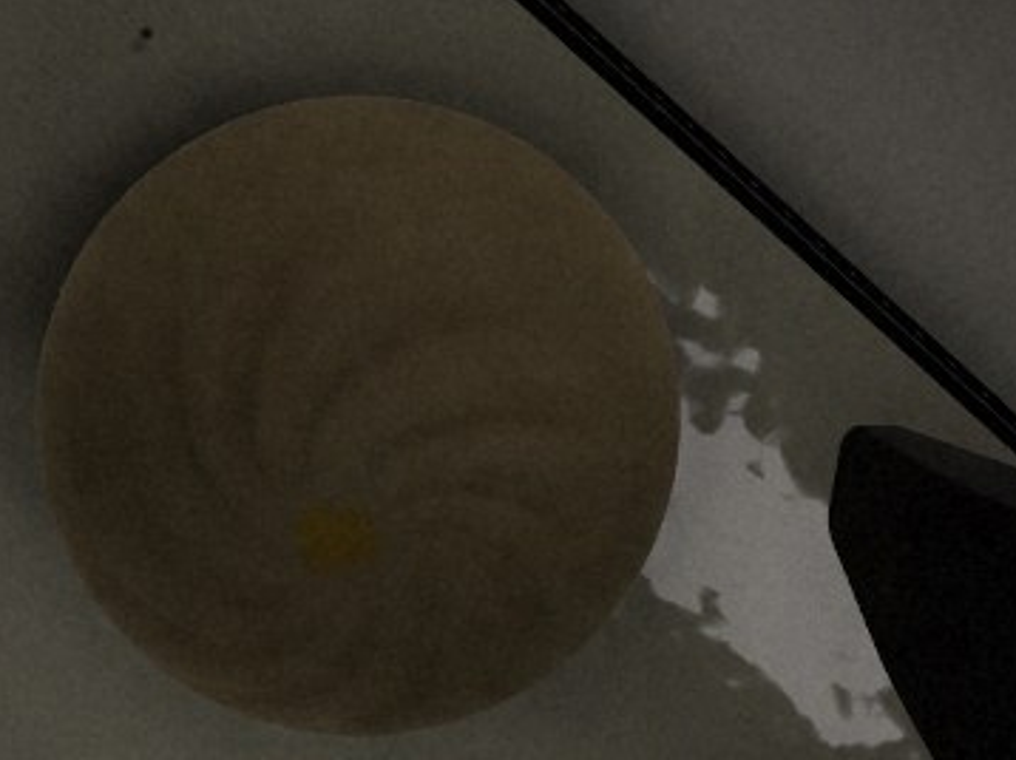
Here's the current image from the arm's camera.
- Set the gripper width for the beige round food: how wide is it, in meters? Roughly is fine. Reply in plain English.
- Edge to edge, the beige round food spans 0.06 meters.
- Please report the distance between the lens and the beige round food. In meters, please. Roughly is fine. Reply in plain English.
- From the lens, the beige round food is about 0.10 meters away.
